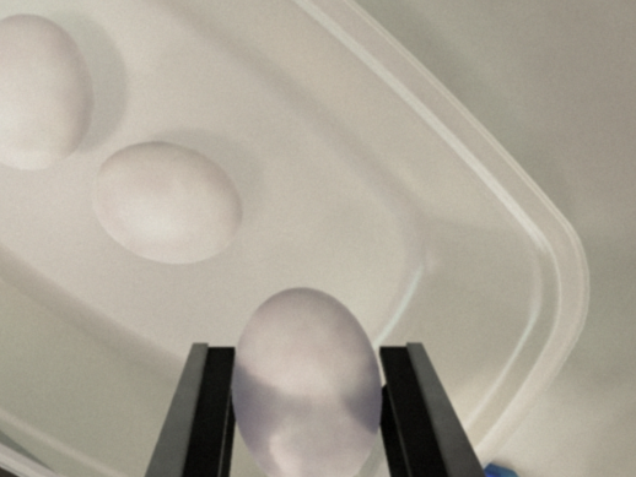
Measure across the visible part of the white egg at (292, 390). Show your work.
Actual size ≈ 4.0 cm
Edge pixels: (232, 390), (381, 390)
Apparent size = 381 - 232 = 149 px
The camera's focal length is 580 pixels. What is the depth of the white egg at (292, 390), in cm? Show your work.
Depth = focal length × actual size / apparent size = 580 × 4.0 / 149 = 15.6 cm
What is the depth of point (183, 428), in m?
0.133
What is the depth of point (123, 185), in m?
0.191
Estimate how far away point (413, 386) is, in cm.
14.8
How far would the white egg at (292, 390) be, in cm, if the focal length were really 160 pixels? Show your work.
Depth = focal length × actual size / apparent size = 160 × 4.0 / 149 = 4.3 cm
